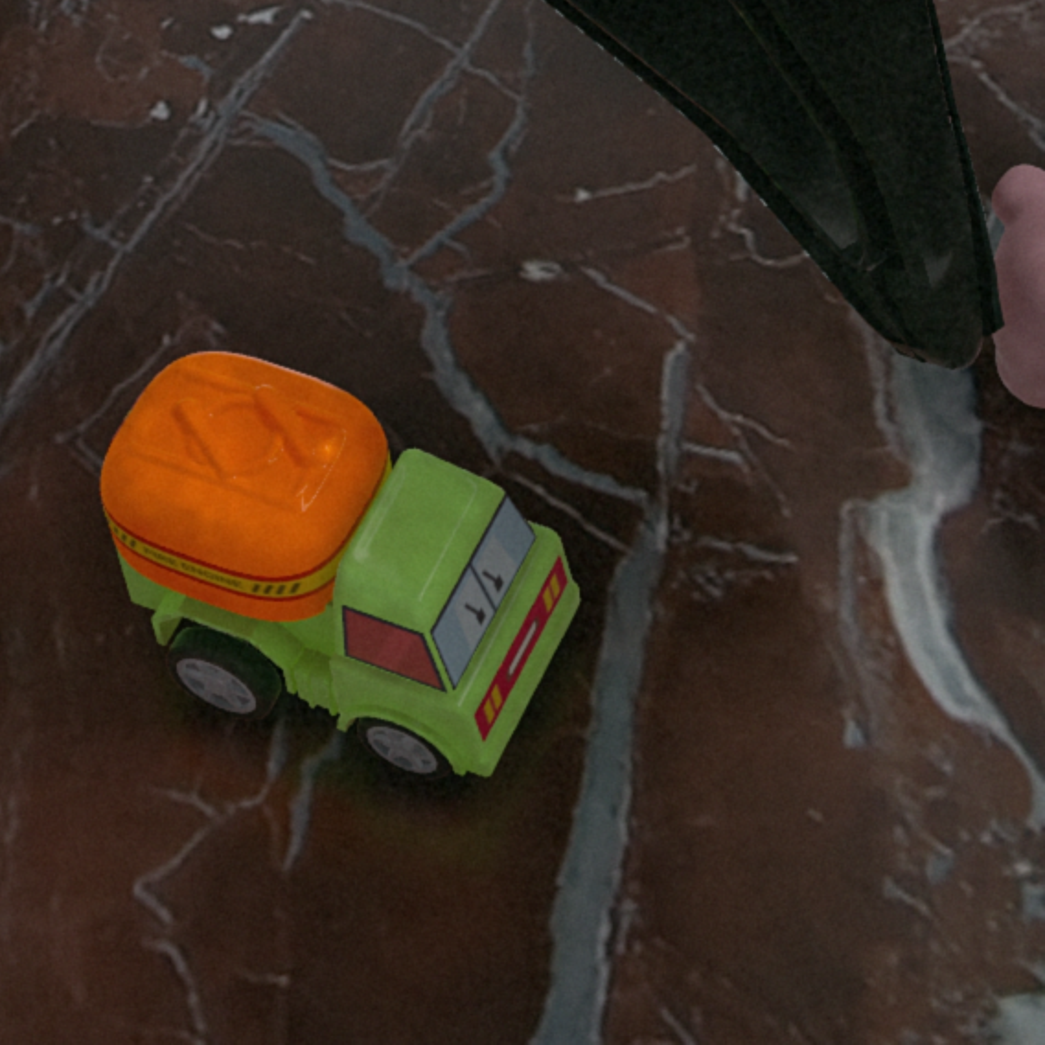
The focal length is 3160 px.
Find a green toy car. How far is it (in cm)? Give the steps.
Pixel: (302, 510)
Edge pixels: (105, 460), (537, 684)
Size in pixels = sqrt((537 - 105)^2 + (684 - 460)^2) = 487 px
Actual size ≈ 5.5 cm
Depth = focal length * actual size / size in pixels = 3160 * 5.5 / 487 = 35.7 cm
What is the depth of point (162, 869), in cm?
35.4
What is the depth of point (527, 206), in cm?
40.2
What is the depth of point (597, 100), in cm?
41.1
